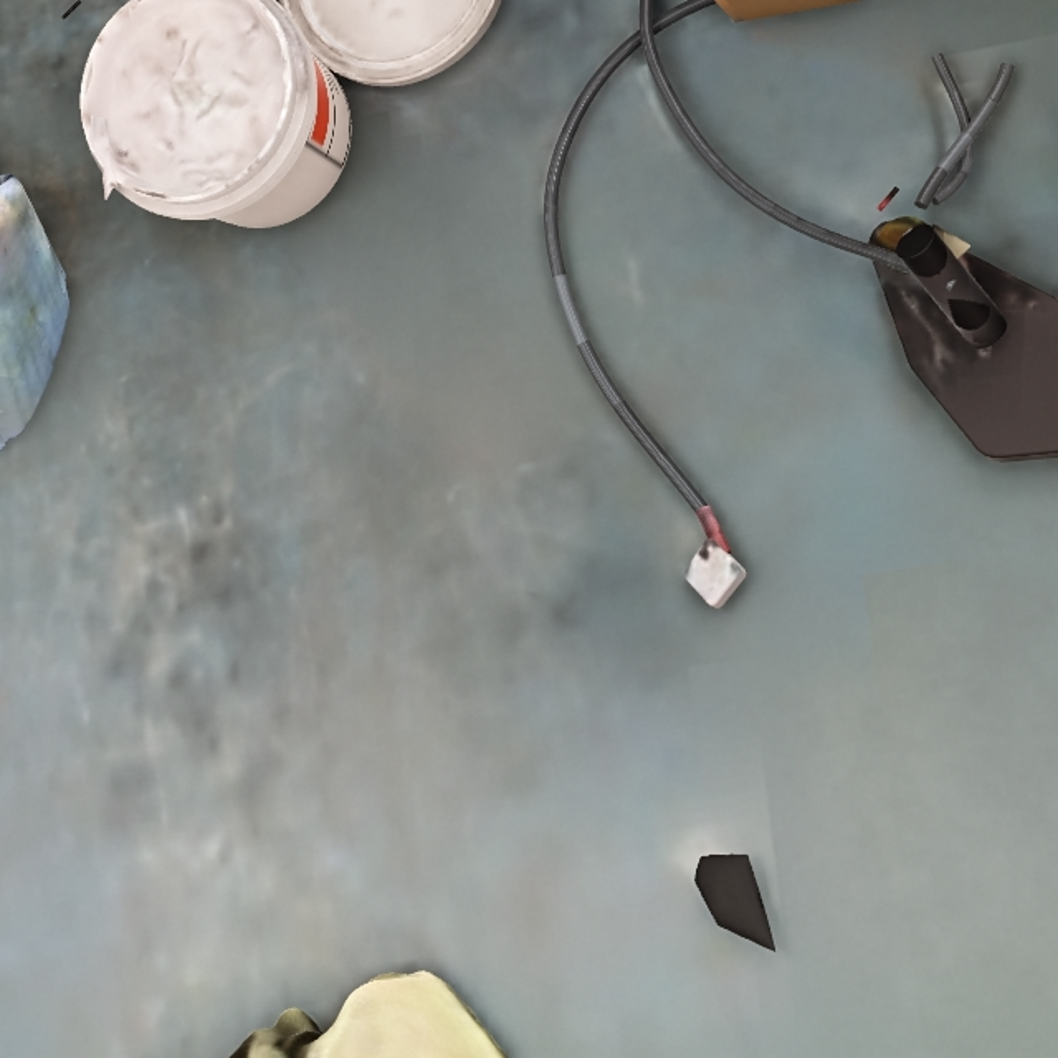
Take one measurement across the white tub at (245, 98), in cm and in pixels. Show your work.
Real size ≈ 14.5 cm
Edges: (81, 114), (350, 114)
Apparent size = 350 − 81 = 269 px
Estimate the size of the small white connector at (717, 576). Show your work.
Real size ≈ 2.6 cm
Edges: (694, 556), (733, 591)
Apparent size = √((733 − 694)² + (591 − 556)²) = 52 px
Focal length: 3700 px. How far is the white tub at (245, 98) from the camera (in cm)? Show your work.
Distance = focal length × real size ÷ apparent size = 3700 × 14.5 ÷ 269 = 199.4 cm
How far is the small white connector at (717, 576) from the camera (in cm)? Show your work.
Distance = focal length × real size ÷ apparent size = 3700 × 2.6 ÷ 52 = 185.0 cm
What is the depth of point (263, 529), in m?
1.962
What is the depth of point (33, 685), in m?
1.994
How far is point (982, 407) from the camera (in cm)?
182.4
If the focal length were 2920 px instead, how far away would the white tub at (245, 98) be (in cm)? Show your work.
Distance = focal length × real size ÷ apparent size = 2920 × 14.5 ÷ 269 = 157.4 cm
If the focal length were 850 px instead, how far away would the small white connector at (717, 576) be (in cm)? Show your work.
Distance = focal length × real size ÷ apparent size = 850 × 2.6 ÷ 52 = 42.5 cm
